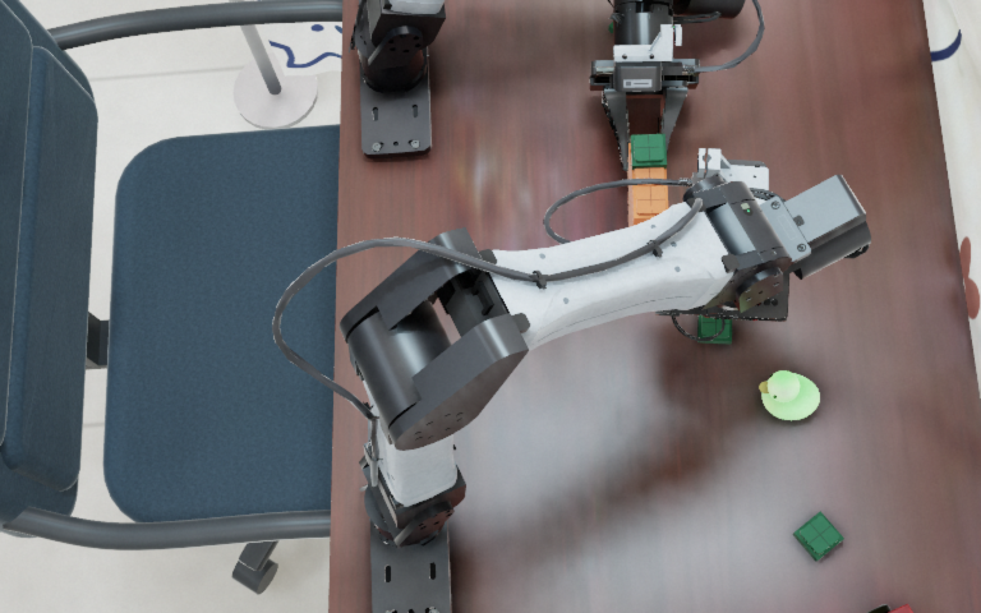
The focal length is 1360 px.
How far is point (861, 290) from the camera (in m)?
1.294
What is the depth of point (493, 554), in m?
1.231
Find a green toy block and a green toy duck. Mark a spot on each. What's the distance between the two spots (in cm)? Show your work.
Green toy block: pixel (815, 537), depth ≈ 120.4 cm
Green toy duck: pixel (790, 397), depth ≈ 122.2 cm
Gap in the image plane ≈ 12.3 cm
Depth gap = 122.2 - 120.4 = 1.8 cm
Distance = √(gap in the image plane² + depth gap²) = √(12.3² + 1.8²) = 12.4 cm
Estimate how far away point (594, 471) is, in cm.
125.1
